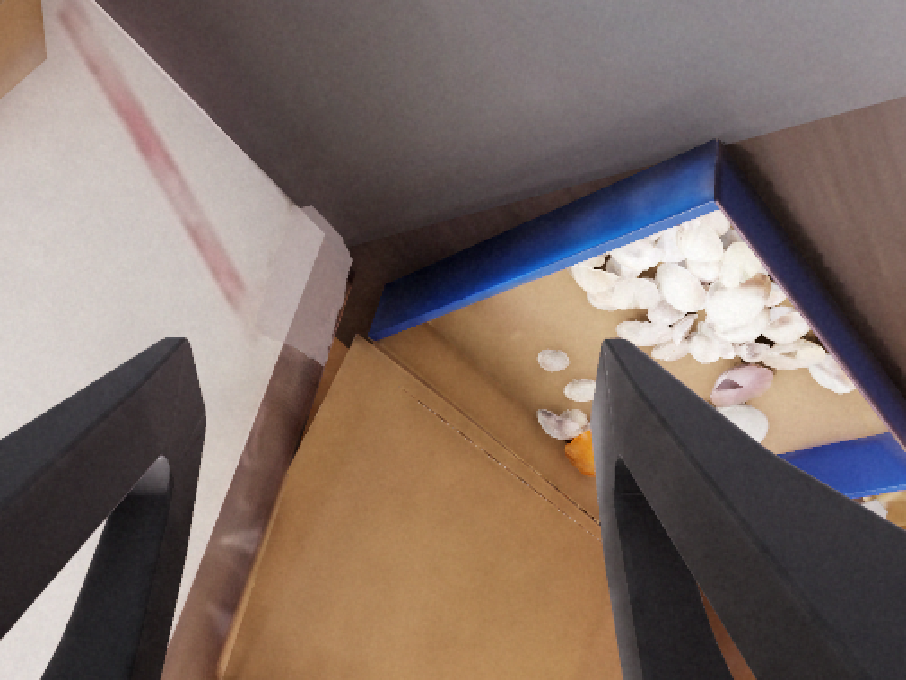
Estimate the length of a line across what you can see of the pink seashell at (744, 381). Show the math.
True size ≈ 3.6 cm
Opposite edges: (710, 393), (772, 373)
Apparent size = √((772 − 710)² + (393 − 373)²) = 65 px
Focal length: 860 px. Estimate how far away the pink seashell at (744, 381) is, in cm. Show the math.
Distance = focal length × true size ÷ apparent size = 860 × 3.6 ÷ 65 = 47.6 cm
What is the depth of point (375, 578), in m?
0.461
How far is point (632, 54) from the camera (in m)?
0.358
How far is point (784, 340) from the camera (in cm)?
46.1
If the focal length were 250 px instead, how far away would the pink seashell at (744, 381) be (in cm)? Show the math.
Distance = focal length × true size ÷ apparent size = 250 × 3.6 ÷ 65 = 13.8 cm
